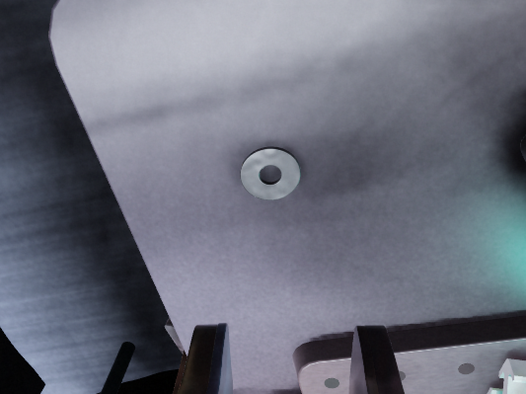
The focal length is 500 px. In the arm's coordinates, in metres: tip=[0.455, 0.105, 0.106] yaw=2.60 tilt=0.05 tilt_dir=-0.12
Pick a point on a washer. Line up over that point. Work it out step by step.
Washer: pixel (263, 156)
Spot straight below the gripper: (296, 207)
Error right in the image ≈ -0.011 m
Error up in the image ≈ 0.020 m
Image right, in the arm's axes = (cos(yaw), sin(yaw)) = (cos(2.60), sin(2.60)) = (-0.857, 0.516)
Image up, in the arm's axes = (-sin(yaw), cos(yaw)) = (-0.516, -0.857)
Move = error right × image right + error up × image up = -0.011 × (-0.857, 0.516) + 0.020 × (-0.516, -0.857) = (-0.001, -0.023) m
Goal = tip + move = (0.455, 0.105) + (-0.001, -0.023) = (0.454, 0.082) m
Distance to move = √((-0.001)² + (-0.023)²) = 0.023 m
Lined up to begin with (within 0.02 m)? 0.023 ≥ 0.02, so no
